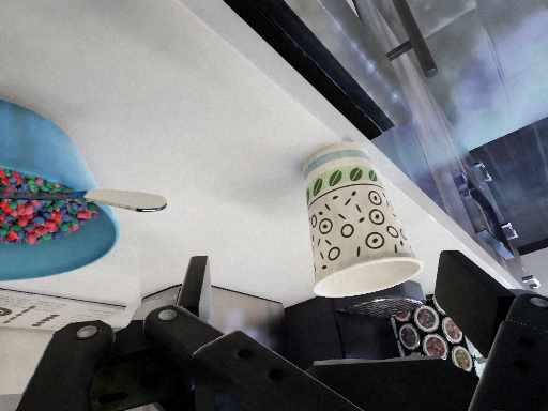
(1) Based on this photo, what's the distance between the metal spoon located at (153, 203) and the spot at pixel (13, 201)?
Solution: Around 13.8cm, point to point.
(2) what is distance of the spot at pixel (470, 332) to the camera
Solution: Roughly 13.7cm from the viewpoint.
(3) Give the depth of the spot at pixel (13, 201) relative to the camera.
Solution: About 28.8cm from the camera.
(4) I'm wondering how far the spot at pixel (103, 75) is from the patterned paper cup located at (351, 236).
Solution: That's roughly 20.0cm.
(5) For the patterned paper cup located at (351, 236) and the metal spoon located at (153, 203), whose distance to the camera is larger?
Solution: The patterned paper cup is farther.
